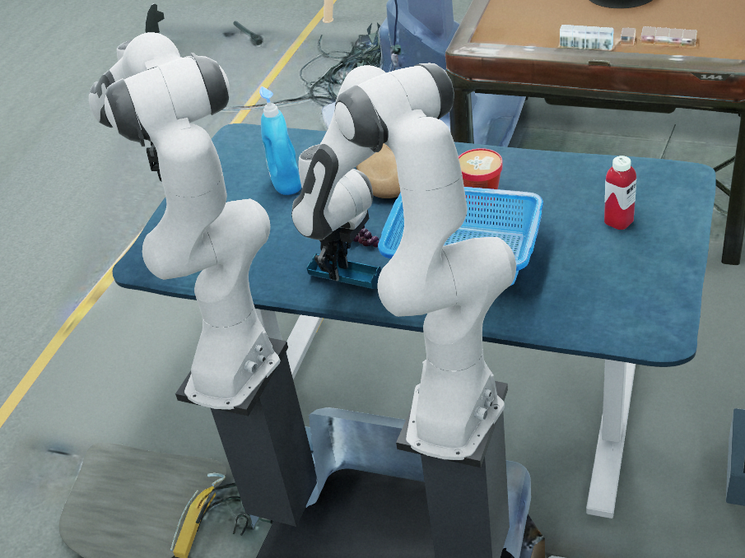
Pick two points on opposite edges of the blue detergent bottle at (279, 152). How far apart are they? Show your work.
Real size ≈ 21.8 cm
Endpoints: (272, 116), (288, 194)
Apparent size = √((288 - 272)² + (194 - 116)²) = 80 px
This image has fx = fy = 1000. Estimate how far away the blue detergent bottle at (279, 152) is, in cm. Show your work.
Distance = focal length × real size / apparent size = 1000 × 21.8 / 80 = 272.5 cm
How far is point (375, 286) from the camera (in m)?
2.318
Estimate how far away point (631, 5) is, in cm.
324.7
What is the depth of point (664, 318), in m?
2.150
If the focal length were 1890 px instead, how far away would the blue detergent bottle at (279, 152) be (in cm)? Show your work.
Distance = focal length × real size / apparent size = 1890 × 21.8 / 80 = 515.0 cm
